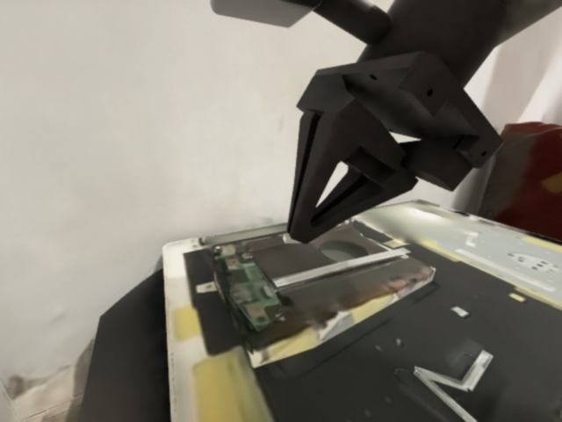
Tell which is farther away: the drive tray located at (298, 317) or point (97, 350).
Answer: point (97, 350)
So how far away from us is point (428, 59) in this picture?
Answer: 8.0 centimeters
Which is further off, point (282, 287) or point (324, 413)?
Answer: point (282, 287)
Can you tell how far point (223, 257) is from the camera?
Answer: 16.7 centimeters
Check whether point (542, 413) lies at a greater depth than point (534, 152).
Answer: no
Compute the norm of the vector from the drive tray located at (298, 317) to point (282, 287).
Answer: 2.4 centimeters
